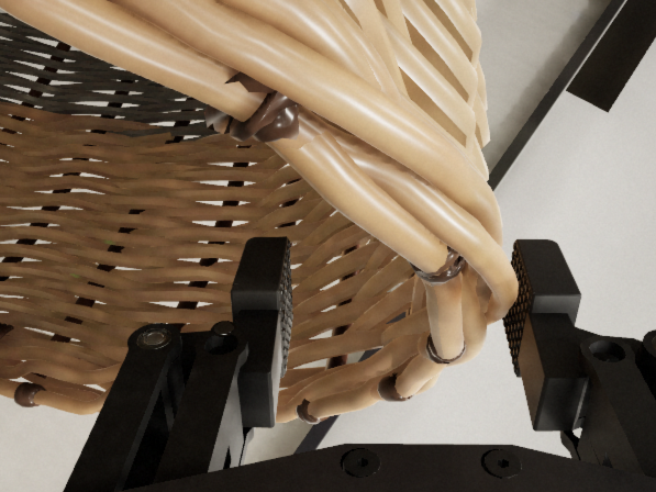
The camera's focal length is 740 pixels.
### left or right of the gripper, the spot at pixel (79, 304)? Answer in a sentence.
Measured against the claw, the spot at pixel (79, 304) lies left.

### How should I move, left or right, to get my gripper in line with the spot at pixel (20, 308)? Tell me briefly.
The spot at pixel (20, 308) lies to the gripper's left.

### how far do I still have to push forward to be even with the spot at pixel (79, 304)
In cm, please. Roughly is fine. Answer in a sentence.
Along the tool axis, the spot at pixel (79, 304) sits beyond the tool tip by 12 cm.

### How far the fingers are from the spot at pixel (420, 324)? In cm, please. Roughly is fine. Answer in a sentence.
The spot at pixel (420, 324) is located 2 cm from the end effector's fingertips.

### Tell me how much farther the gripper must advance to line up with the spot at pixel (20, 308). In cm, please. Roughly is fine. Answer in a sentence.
The approach-axis offset between the TCP and the spot at pixel (20, 308) is 12 cm.

